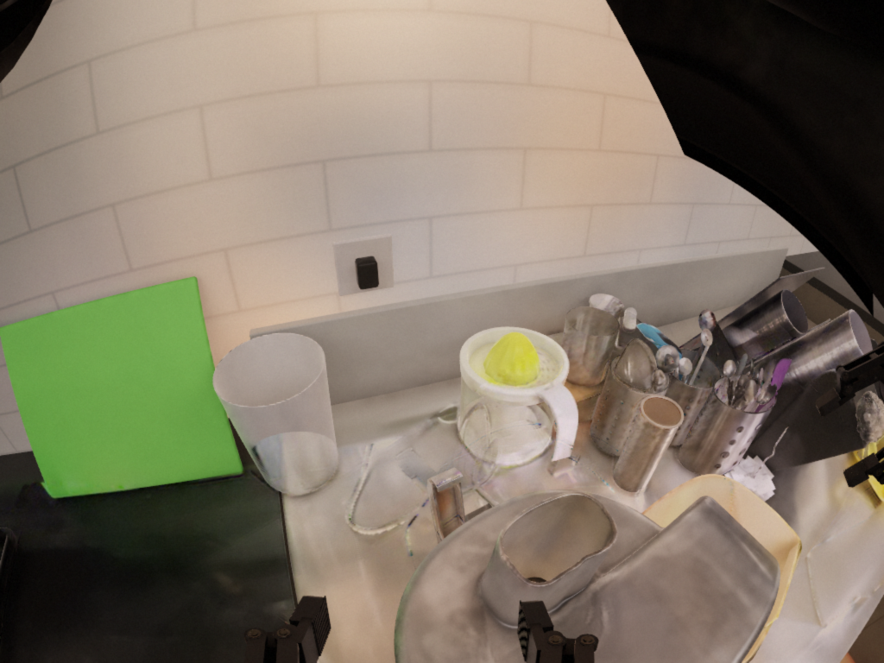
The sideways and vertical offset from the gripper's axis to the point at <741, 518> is 31.3 cm right and 8.3 cm down.
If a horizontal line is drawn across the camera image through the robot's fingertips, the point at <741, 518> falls above it.
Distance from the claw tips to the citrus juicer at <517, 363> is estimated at 43.7 cm.
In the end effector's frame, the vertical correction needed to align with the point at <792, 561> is 9.6 cm down.
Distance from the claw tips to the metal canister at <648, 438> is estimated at 44.9 cm.
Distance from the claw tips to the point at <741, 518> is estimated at 37.5 cm.
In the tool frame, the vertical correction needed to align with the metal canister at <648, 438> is 3.0 cm down.
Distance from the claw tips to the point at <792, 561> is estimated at 34.8 cm.
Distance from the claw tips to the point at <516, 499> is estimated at 14.8 cm.
